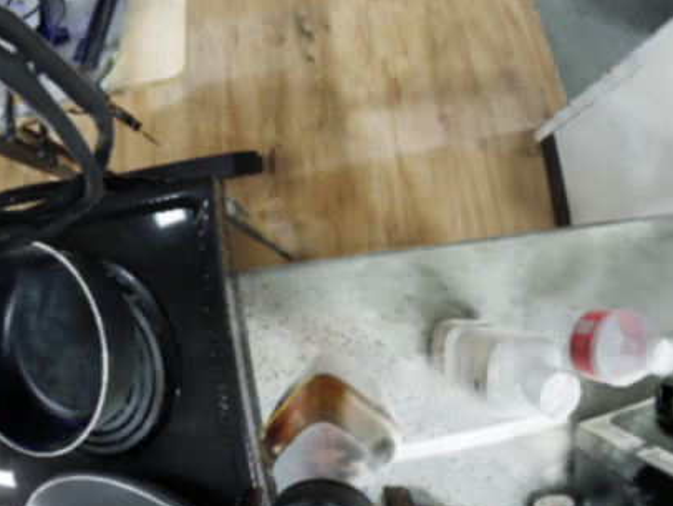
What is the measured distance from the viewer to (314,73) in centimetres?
136.0

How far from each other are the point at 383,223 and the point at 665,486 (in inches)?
44.23

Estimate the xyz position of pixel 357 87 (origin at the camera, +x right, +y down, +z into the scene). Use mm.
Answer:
(71, -559, 1358)

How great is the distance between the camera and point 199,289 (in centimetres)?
38.9

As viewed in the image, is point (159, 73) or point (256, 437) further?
point (159, 73)

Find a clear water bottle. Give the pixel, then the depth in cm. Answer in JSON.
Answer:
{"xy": [595, 355], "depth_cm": 29.3}

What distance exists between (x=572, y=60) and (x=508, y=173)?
23.74 inches

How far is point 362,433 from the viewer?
185 millimetres

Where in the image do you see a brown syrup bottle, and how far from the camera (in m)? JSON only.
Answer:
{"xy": [310, 438], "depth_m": 0.168}

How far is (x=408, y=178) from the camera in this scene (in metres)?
1.336

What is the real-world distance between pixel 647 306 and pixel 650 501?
0.267 metres

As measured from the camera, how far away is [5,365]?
351 millimetres

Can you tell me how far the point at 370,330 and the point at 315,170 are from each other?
0.964 metres

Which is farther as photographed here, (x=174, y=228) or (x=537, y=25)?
(x=537, y=25)

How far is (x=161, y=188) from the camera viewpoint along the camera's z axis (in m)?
0.389

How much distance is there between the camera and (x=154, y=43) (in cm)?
51.8

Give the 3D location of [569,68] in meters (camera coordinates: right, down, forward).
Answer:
(0.905, -0.718, 1.377)

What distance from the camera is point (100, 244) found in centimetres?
39.2

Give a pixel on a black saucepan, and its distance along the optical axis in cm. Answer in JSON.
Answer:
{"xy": [65, 375], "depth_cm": 36.7}

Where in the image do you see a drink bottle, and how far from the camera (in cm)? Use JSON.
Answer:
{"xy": [504, 359], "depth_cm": 26.9}

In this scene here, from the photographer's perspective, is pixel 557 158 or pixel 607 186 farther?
pixel 557 158
